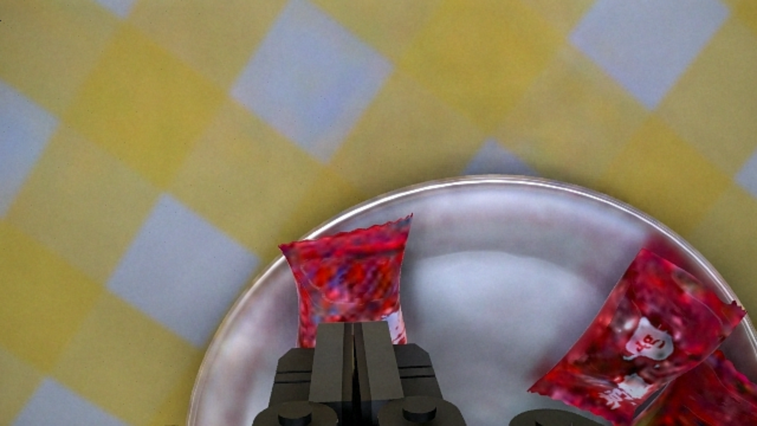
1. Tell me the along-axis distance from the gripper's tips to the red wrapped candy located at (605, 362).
The approach depth from the fingertips to the red wrapped candy located at (605, 362) is about 3 centimetres.
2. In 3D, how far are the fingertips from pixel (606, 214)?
From the end effector fingertips to pixel (606, 214) it is 7 centimetres.
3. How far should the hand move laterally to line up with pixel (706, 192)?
To line the gripper up with pixel (706, 192), it needs to move 8 centimetres to the right.
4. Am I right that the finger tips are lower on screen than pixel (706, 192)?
Yes.
